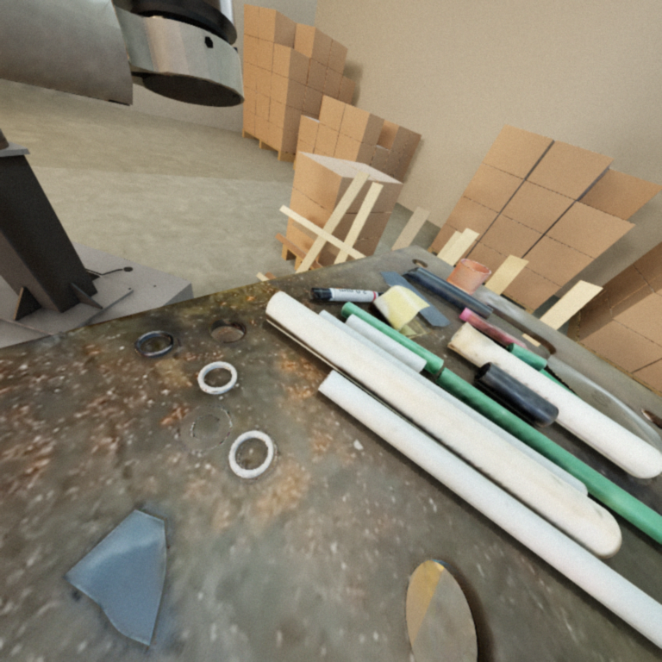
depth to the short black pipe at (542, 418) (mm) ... 223
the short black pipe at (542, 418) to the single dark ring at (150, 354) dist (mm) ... 356
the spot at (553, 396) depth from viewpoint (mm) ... 236
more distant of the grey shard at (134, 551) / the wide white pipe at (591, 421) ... wide white pipe
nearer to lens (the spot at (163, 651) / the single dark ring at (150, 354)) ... spot at (163, 651)
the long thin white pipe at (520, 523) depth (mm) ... 148
